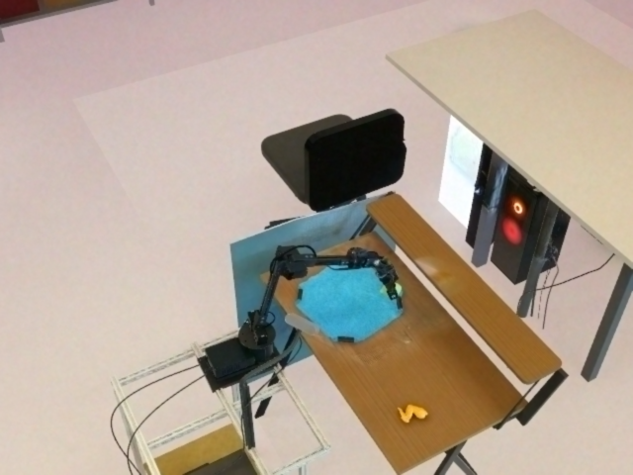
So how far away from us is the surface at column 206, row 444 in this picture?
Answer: 2.64 m
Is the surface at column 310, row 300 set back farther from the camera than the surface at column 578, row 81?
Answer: no
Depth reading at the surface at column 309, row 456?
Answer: 2.08 m
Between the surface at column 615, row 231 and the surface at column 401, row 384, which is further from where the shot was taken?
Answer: the surface at column 615, row 231
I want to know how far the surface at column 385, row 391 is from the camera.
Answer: 2.14 m
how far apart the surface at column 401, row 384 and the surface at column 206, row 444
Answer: 0.83 m
